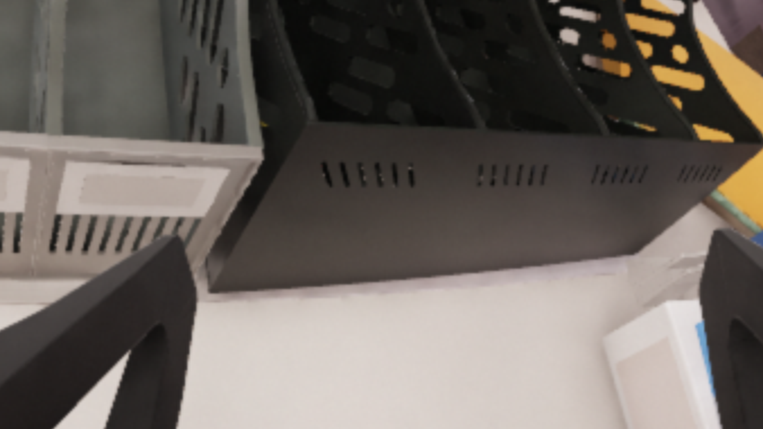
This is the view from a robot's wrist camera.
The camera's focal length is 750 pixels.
Give me the range from the camera to the black file organizer at pixel (520, 138). Use millimetres. 321
How far is the grey file organizer at pixel (23, 30) from where the fingertips are in millimetres? 344
Distance from the jaw tips to pixel (305, 55) along the approach axis in millimetres? 312
For the next grasp on the black file organizer at pixel (520, 138), shift left or shift right? right
What lateral correction lines the TCP up with pixel (305, 55) in millimetres? Use signs: + is left. 83
